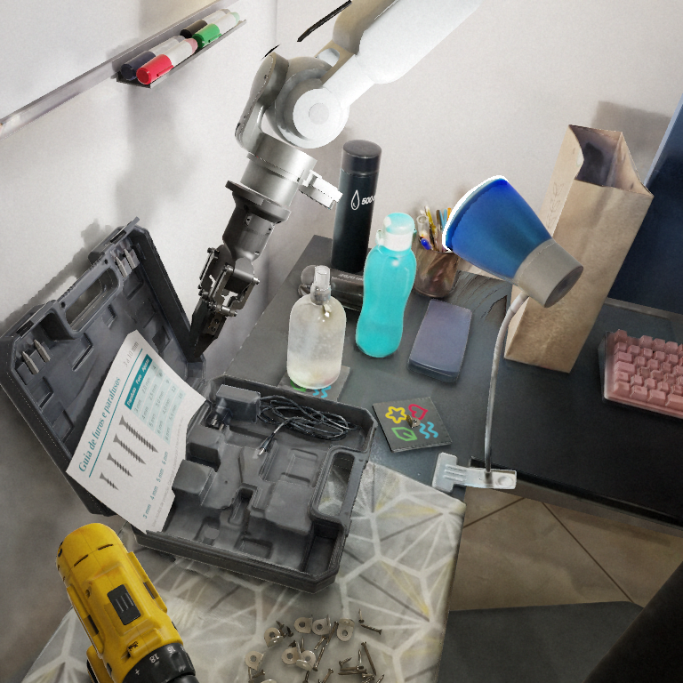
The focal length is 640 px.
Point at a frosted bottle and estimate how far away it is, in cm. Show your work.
Position in the image: (317, 366)
Edges: (289, 333), (344, 339)
Size in pixels = √((344 − 289)² + (339 − 333)²) = 55 px
True size ≈ 7.4 cm
Distance from the camera = focal length × true size ÷ size in pixels = 640 × 7.4 ÷ 55 = 86.1 cm
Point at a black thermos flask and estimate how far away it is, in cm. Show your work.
Position in the image: (352, 188)
Edges: (334, 218), (371, 222)
Size in pixels = √((371 − 334)² + (222 − 218)²) = 37 px
True size ≈ 6.3 cm
Distance from the camera = focal length × true size ÷ size in pixels = 640 × 6.3 ÷ 37 = 109.0 cm
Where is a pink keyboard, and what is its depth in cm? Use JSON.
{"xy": [625, 376], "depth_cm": 94.8}
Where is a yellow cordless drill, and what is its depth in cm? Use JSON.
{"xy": [112, 626], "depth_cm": 42.8}
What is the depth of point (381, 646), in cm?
64.0
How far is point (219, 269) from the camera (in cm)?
74.2
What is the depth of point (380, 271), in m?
0.869
